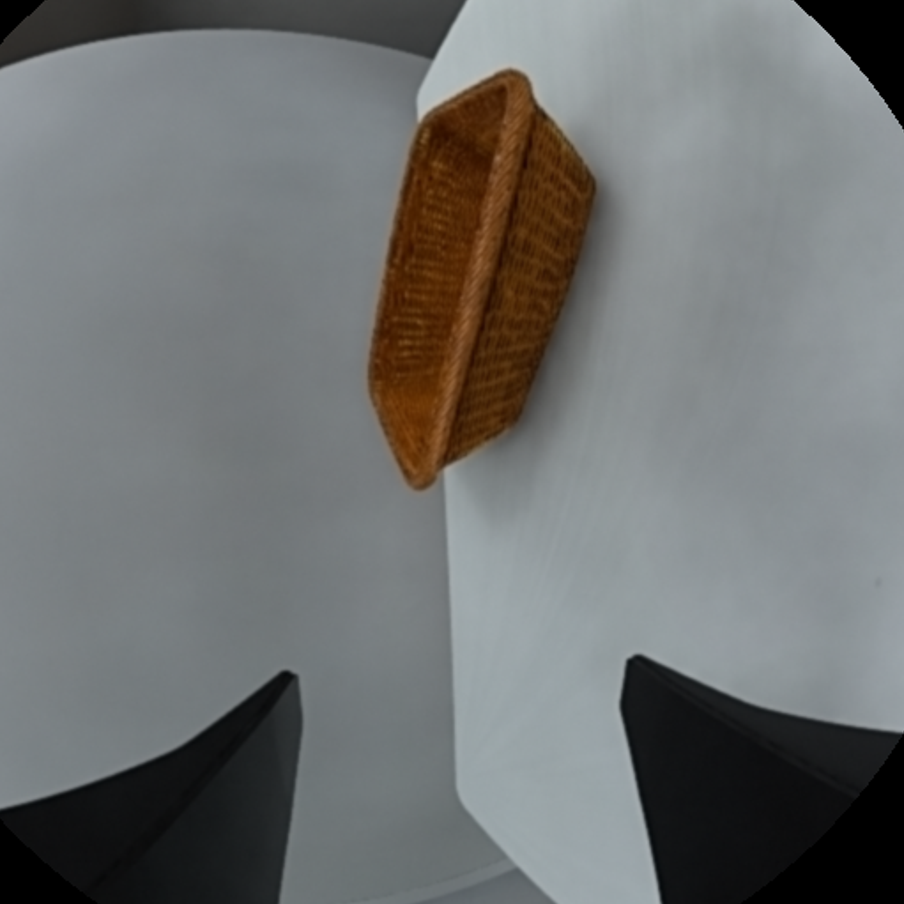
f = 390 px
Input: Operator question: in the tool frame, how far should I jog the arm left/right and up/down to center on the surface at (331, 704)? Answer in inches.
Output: 4.5 in left; 9.1 in down.
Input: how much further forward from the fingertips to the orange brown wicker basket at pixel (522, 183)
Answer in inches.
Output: 3.8 in.
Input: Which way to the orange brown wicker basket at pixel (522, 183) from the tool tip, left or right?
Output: Right.
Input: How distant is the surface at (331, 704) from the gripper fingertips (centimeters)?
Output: 44.6 cm.
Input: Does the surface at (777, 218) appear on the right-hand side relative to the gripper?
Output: Yes.
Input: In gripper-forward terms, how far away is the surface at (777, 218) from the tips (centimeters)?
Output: 3.1 cm.
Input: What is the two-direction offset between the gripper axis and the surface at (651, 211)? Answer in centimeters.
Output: 13.0 cm right; 19.4 cm up.
